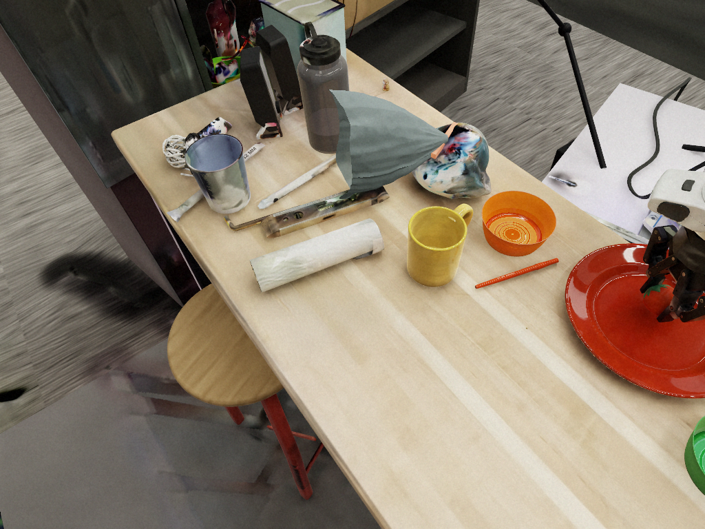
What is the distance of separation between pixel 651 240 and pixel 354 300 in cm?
43.4

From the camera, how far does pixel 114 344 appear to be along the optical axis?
6.139 ft

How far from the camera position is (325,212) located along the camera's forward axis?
86.4 cm

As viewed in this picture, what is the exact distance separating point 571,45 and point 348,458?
1.177 metres

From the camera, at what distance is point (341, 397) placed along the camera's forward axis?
26.55 inches

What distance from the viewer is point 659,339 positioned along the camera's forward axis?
701 millimetres

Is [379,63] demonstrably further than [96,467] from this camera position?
Yes

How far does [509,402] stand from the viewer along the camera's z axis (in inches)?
25.98

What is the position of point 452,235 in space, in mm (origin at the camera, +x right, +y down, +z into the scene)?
(159, -47, 769)

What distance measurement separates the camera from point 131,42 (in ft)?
3.919

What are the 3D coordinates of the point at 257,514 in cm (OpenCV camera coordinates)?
(-28.9, 76.4, 147.6)

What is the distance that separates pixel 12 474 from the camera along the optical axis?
1.596 m

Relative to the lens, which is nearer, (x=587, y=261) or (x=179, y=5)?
(x=587, y=261)

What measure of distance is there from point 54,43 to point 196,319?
69.3 cm

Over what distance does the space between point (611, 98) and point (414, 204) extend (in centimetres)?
83.4

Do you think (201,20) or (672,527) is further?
(201,20)

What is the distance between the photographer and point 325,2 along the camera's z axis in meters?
1.043

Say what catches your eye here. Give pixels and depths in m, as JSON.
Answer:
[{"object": "spirit level", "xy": [334, 205], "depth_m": 0.874}, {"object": "black speaker", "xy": [264, 114], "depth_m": 0.973}, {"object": "yellow mug", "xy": [446, 239], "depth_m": 0.788}, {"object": "tied bag", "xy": [365, 143], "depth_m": 0.739}, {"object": "shiny container", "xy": [228, 193], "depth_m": 0.848}, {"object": "orange container", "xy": [521, 235], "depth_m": 0.830}]
